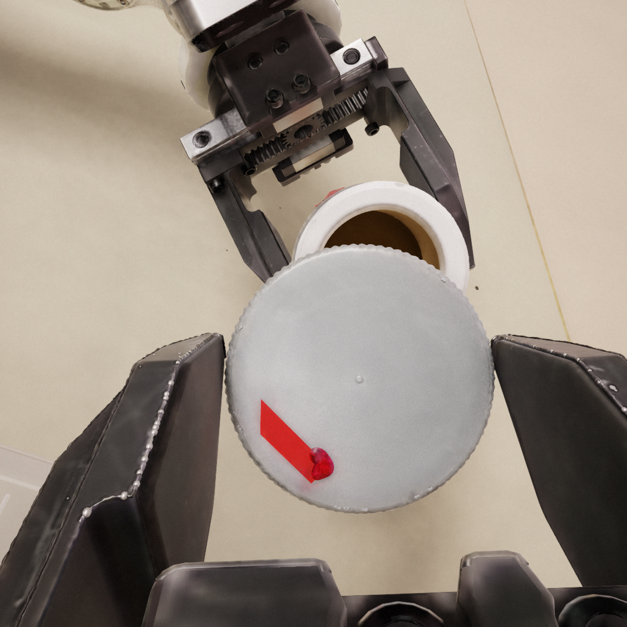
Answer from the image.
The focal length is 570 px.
What's the camera's distance to the point at (623, 376), in centimeters? Just the number. -> 7.3
Give me the range from the camera to the point at (0, 134). Give it in centimeters. Just the number. -> 28.0
Depth of the grey jar lid at pixel (355, 401) from the viewer, in centimeters? Just the number. -> 10.4
The point at (209, 165) or the point at (174, 117): which one is nearer the camera? -> point at (209, 165)
